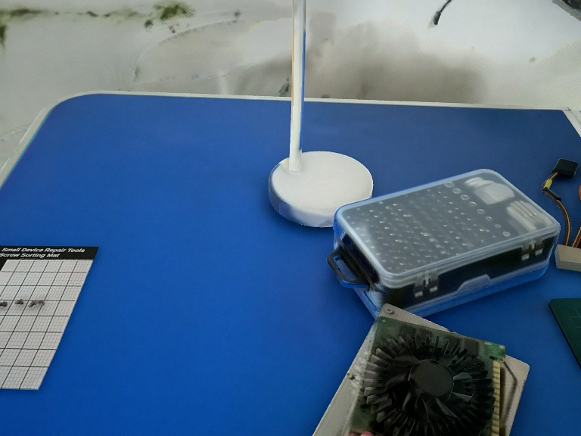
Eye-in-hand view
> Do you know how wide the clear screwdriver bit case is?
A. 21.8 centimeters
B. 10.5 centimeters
B.
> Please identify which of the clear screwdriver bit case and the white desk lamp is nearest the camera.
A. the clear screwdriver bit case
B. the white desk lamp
A.
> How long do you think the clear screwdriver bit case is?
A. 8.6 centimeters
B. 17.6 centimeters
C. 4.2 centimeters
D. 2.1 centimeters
B.
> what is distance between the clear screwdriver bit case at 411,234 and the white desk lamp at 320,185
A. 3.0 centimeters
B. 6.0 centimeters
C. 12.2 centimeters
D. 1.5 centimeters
C.
